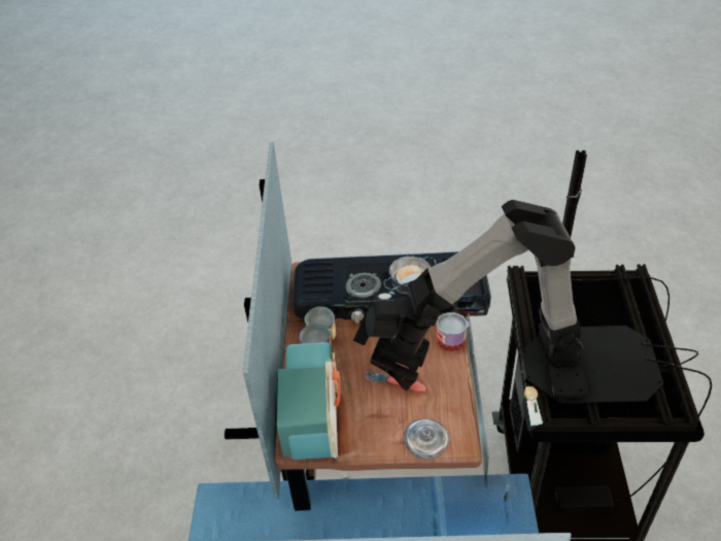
| camera depth of the silver pot lid at (430, 445) (meters) | 1.49 |
| distance from camera to the spot at (363, 377) (meters) | 1.63 |
| distance camera to the spot at (621, 426) (meters) | 1.56 |
| larger camera distance the spot at (304, 426) or the spot at (541, 522) | spot at (541, 522) |
| camera-to-spot at (591, 518) distance (meters) | 1.97 |
| the spot at (303, 278) depth estimate (meters) | 1.80 |
| distance from camera to the spot at (633, 290) (meters) | 1.86 |
